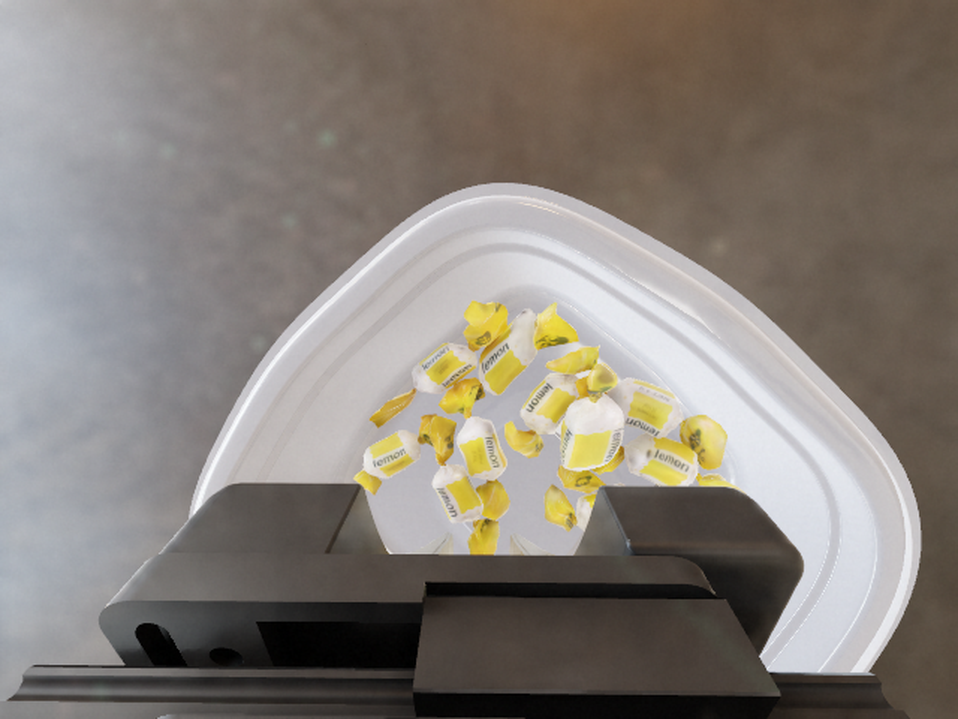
> Estimate the distance between the camera and the spot at (310,50). (in m) Tell me briefly.
The spot at (310,50) is at a depth of 0.16 m.
> Tell me the along-axis distance from the gripper's tips to the spot at (844,195). (in m) Answer in a sentence.
The along-axis distance from the fingertips to the spot at (844,195) works out to 0.05 m.
> Work out how the tool tip must move in its own frame to touch the spot at (48,318). (in m) Answer in a sentence.
Reaching the spot at (48,318) means the fingers travel 0.21 m to the left, 0.07 m up and 0.07 m forward.
> How much do I need to move up or down, in my own frame, to center the gripper on the spot at (844,195)? (in m) Answer in a sentence.
In the wrist view, the vertical jog that puts the tool tip in line with the spot at (844,195) is 0.13 m up.
